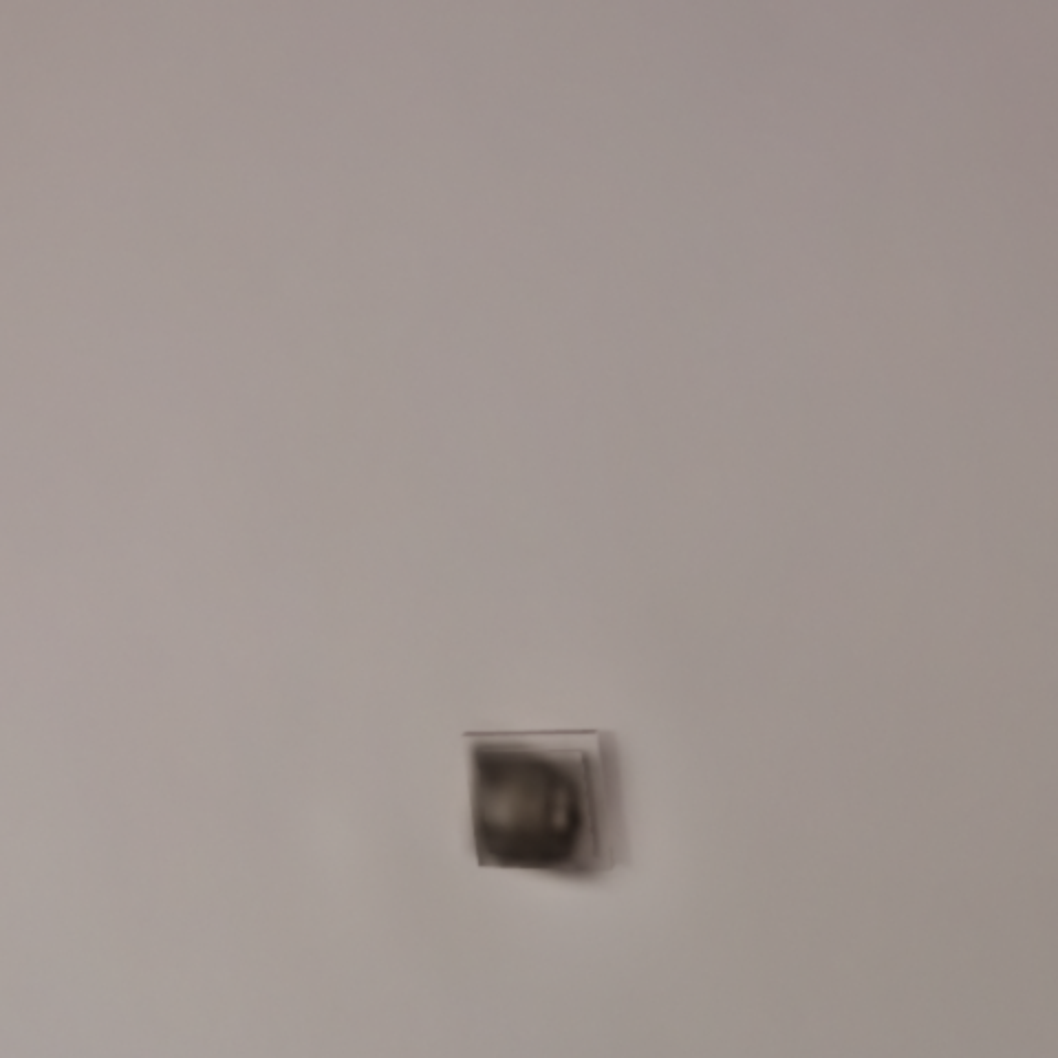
### will need to grip the dark square wall fixture seen at (558, 821), how wide is it
Use cm. Just the number.
9

